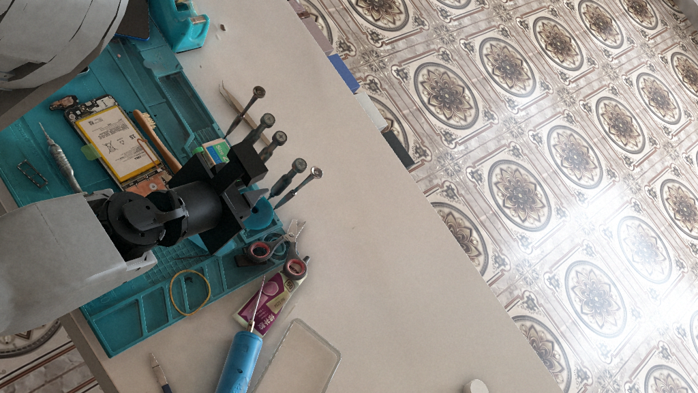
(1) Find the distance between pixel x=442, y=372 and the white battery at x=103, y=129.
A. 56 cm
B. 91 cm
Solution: A.
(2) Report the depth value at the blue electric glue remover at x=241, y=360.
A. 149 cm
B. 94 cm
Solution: B.
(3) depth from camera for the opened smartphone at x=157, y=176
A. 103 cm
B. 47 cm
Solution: A.
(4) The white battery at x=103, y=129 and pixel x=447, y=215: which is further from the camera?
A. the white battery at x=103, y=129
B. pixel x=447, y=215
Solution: B.
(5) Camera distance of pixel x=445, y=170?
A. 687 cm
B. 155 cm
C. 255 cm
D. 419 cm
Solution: C.
